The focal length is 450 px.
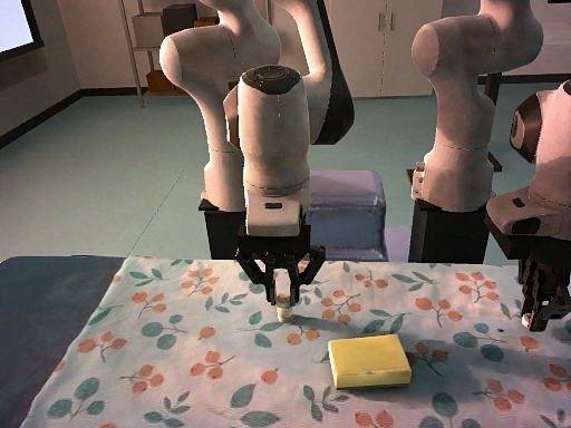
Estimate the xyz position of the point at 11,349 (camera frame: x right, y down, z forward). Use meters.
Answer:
(-0.421, 0.208, 0.694)

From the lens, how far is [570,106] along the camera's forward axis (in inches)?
19.46

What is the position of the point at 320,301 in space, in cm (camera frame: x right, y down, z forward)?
(5.9, 14.6, 75.2)

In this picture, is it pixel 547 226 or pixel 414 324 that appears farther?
pixel 414 324

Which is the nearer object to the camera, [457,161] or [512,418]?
[512,418]

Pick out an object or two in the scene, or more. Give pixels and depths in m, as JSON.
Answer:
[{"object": "yellow sponge", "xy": [374, 353], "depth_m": 0.613}]

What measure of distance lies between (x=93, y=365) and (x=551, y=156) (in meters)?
0.668

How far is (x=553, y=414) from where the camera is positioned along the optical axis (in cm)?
55.7

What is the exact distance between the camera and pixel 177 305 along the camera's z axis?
762mm

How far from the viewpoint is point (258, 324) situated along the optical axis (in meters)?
0.714

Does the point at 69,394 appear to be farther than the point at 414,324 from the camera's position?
No

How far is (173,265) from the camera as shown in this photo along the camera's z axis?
86.2cm

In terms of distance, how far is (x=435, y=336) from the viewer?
2.221 ft

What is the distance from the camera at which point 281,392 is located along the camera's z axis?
0.602m

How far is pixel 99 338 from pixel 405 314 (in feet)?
1.577

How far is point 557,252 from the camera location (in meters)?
0.568

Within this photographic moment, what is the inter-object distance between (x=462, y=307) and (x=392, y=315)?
11.7cm

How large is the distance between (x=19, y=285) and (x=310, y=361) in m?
0.563
